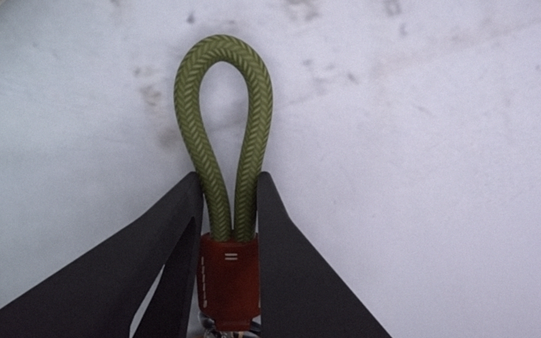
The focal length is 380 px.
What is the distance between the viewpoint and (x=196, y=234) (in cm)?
11.8

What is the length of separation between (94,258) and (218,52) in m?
0.062

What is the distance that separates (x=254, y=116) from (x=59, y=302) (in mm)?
69

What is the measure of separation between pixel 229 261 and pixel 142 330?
34 mm

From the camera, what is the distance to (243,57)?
0.349 ft

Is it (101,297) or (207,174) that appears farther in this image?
(207,174)

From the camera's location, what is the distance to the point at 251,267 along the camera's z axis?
12.9 centimetres

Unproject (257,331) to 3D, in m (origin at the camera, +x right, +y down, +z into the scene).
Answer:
(-0.005, 0.060, 0.140)

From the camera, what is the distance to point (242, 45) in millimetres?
106

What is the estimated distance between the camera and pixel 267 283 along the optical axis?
0.066 metres

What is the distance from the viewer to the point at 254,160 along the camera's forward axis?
115 millimetres

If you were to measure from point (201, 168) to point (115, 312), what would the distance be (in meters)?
0.058

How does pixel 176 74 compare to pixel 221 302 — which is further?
pixel 221 302

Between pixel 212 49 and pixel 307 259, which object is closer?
pixel 307 259

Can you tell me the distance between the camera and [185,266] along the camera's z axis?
11.0 centimetres

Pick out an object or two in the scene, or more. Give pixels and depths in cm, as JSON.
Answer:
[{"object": "green loop keychain", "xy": [227, 267], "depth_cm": 12.7}]

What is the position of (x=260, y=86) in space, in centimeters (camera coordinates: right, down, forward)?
(-0.3, -2.4, 10.9)

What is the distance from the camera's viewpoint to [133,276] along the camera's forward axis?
7.1 centimetres
